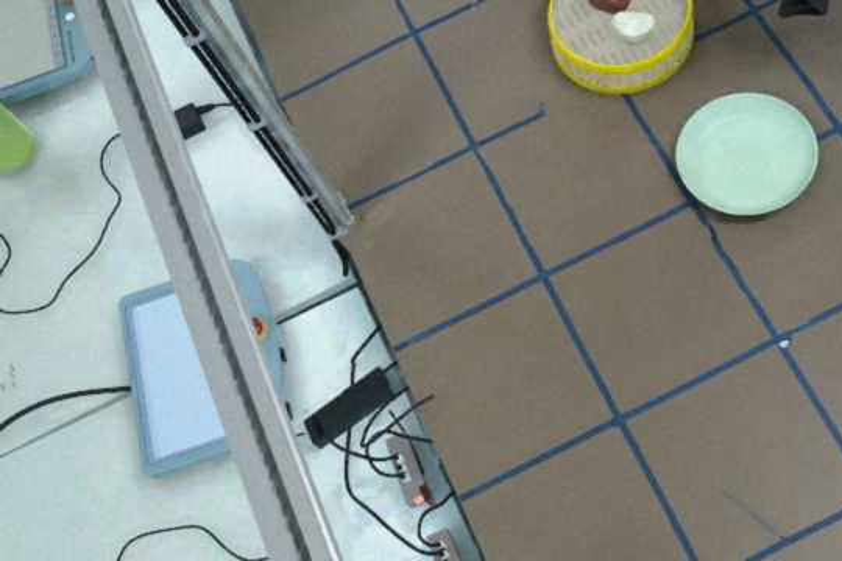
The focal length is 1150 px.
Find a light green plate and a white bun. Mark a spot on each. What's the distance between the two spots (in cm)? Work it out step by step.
Light green plate: at (721, 156), depth: about 167.3 cm
White bun: at (630, 30), depth: about 172.1 cm
Gap across the image: about 23.1 cm
Depth gap = 172.1 - 167.3 = 4.8 cm
Total distance = sqrt(gap across the image^2 + depth gap^2) = sqrt(23.1^2 + 4.8^2) = 23.6 cm
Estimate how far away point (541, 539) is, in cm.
150.9
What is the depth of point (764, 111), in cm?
168.1
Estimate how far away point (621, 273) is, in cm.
163.6
